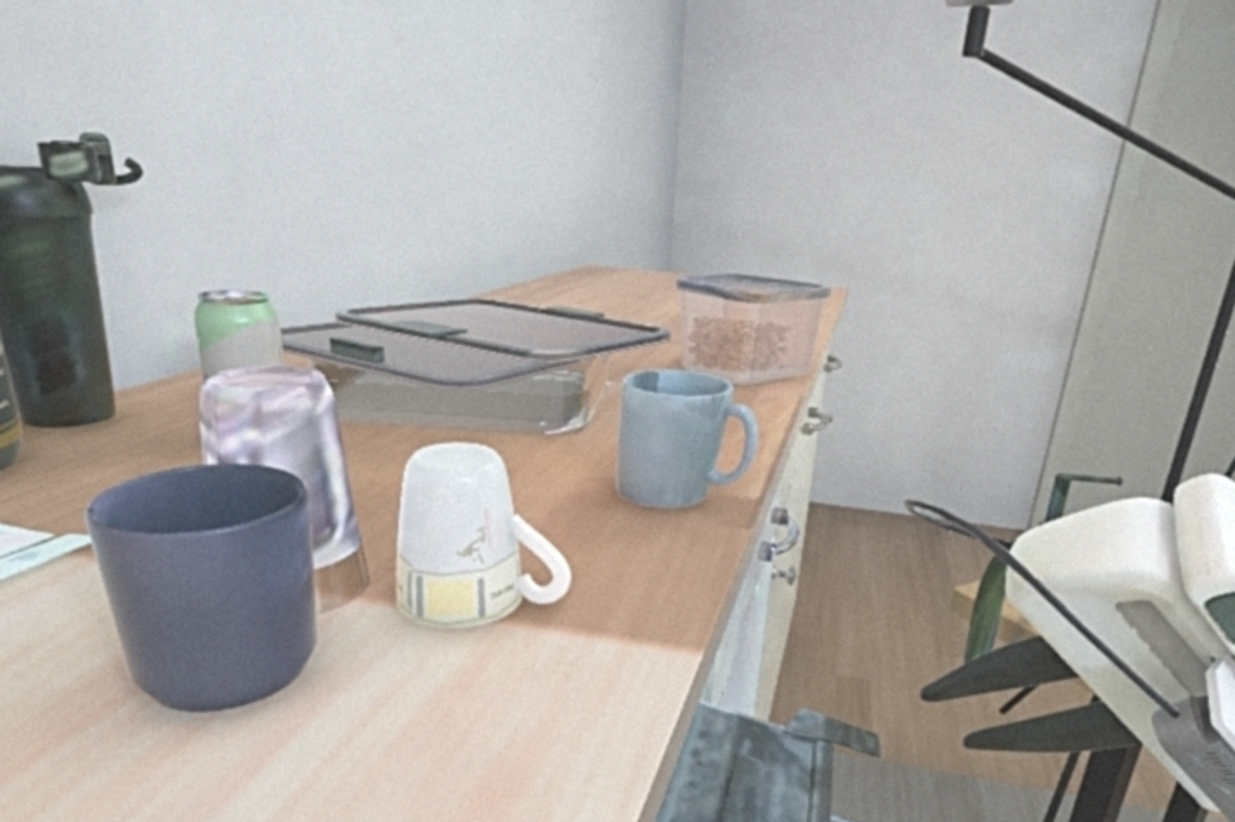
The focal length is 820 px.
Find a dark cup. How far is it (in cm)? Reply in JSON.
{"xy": [248, 567], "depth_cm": 35.0}
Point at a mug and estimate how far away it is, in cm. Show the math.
Pixel: (659, 413)
Opposite edges: (617, 438), (757, 438)
Span in the image = 757 - 617 = 140 px
Physical span ≈ 10.7 cm
Depth = focal length · physical span / span in the image = 820 · 10.7 / 140 = 62.7 cm
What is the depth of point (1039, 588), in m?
0.336
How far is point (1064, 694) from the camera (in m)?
2.068
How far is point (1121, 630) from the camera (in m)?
0.375
